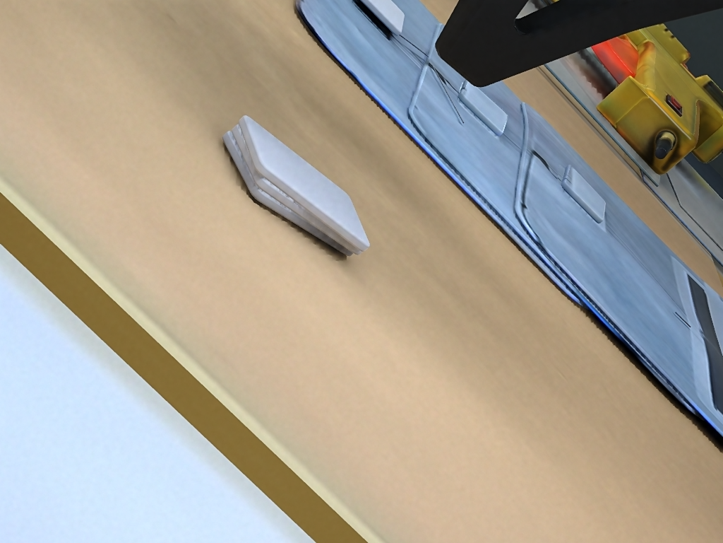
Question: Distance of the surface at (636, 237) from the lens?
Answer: I'd say 67.3 cm.

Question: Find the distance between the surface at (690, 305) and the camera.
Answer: About 66.3 cm from the camera.

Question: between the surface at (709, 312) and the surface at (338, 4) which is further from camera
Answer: The surface at (709, 312) is the farther one.

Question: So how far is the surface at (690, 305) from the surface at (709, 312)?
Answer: 2.5 cm or so.

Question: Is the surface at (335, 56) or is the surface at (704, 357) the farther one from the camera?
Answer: The more distant is the surface at (704, 357).

